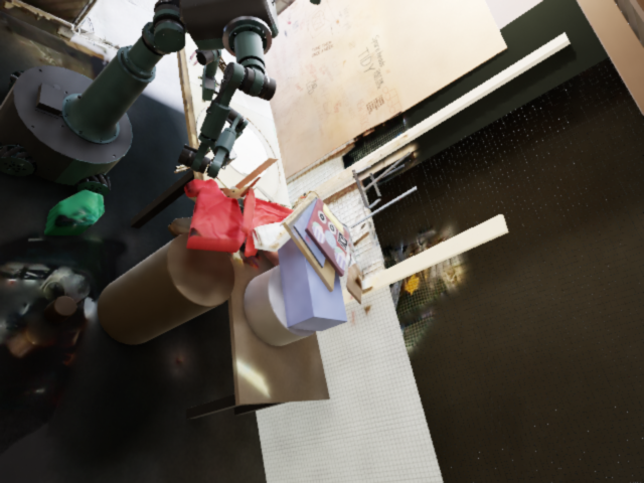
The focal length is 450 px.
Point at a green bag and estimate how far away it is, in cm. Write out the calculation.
Pixel: (76, 214)
Endpoints: (44, 231), (103, 200)
Apparent span = sqrt((103 - 44)^2 + (231 - 200)^2) = 67 px
Actual span: about 28.0 cm
Distance = focal length * actual span / apparent span = 450 * 28.0 / 67 = 188.1 cm
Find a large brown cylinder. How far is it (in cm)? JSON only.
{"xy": [160, 281], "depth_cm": 166.0}
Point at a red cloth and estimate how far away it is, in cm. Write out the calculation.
Pixel: (213, 213)
Endpoints: (192, 216), (242, 214)
Apparent span = sqrt((242 - 192)^2 + (216 - 214)^2) = 50 px
Actual span: about 19.6 cm
Distance = focal length * actual span / apparent span = 450 * 19.6 / 50 = 176.4 cm
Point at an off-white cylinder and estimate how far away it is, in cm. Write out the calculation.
Pixel: (268, 293)
Endpoints: (255, 277), (290, 342)
Apparent span = sqrt((290 - 255)^2 + (342 - 277)^2) = 74 px
Actual span: about 31.7 cm
Distance = focal length * actual span / apparent span = 450 * 31.7 / 74 = 192.8 cm
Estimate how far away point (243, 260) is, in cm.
199.2
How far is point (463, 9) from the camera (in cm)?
189.7
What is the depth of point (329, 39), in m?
2.359
